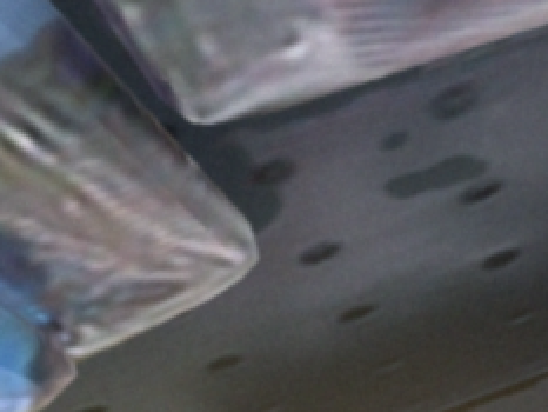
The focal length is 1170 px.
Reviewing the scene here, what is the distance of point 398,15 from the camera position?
0.109m

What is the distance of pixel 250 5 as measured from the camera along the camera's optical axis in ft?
0.335

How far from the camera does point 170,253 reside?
132 millimetres

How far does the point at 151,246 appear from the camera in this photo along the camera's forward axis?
0.425 ft

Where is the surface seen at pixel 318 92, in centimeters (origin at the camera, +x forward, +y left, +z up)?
(11.6, -0.4, 1.1)

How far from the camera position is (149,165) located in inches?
4.60

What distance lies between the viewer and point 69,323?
0.457 feet

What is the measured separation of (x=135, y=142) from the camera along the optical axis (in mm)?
114

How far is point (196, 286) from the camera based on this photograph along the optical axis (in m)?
0.140

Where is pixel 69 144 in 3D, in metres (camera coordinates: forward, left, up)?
(0.110, 0.019, 0.006)

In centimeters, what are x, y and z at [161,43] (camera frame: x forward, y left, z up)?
(10.3, 1.0, 1.4)

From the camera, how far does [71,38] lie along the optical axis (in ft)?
0.333
